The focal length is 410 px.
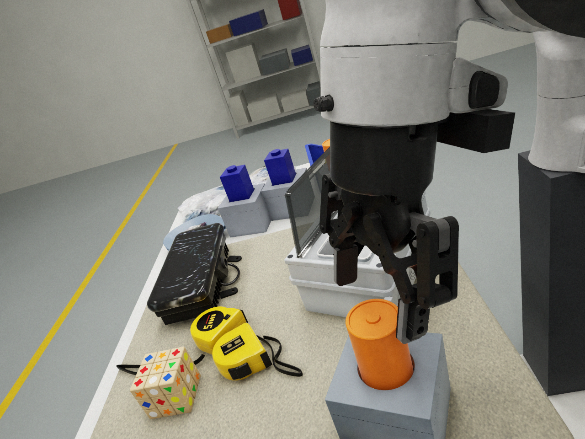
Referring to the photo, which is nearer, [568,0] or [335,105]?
[568,0]

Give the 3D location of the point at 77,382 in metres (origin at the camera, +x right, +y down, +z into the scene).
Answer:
(-0.926, 0.701, 1.788)

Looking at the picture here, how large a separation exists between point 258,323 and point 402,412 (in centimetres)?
30.2

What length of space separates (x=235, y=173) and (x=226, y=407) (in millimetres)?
518

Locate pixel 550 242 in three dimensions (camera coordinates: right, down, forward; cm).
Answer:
(54.4, 4.9, 87.4)

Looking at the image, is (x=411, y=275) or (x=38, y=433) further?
(x=38, y=433)

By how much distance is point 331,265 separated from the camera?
1.698 ft

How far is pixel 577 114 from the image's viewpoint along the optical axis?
758mm

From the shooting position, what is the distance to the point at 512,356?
44.6 centimetres

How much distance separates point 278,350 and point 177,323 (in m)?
0.21

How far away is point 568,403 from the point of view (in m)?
1.08

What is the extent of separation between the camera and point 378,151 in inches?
10.49

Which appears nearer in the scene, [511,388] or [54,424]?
[511,388]

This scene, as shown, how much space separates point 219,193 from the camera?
1.15 m

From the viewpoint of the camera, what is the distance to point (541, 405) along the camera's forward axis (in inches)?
15.48

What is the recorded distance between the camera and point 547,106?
785 mm

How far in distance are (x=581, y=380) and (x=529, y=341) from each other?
0.14 metres
